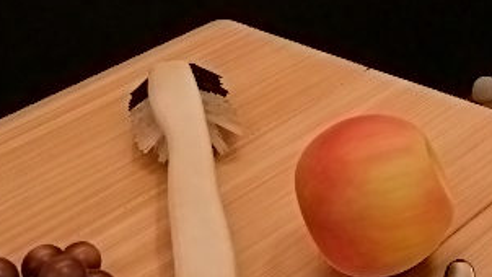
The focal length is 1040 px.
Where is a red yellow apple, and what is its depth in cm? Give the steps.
Pixel: (375, 230)
Endpoints: (337, 122), (410, 268)
Size in the image = sqrt((410 - 337)^2 + (268 - 122)^2) = 163 px
True size ≈ 7.3 cm
Depth = focal length * true size / size in the image = 1040 * 7.3 / 163 = 46.6 cm
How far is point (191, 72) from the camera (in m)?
0.617
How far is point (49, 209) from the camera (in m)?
0.554
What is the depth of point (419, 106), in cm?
62.5
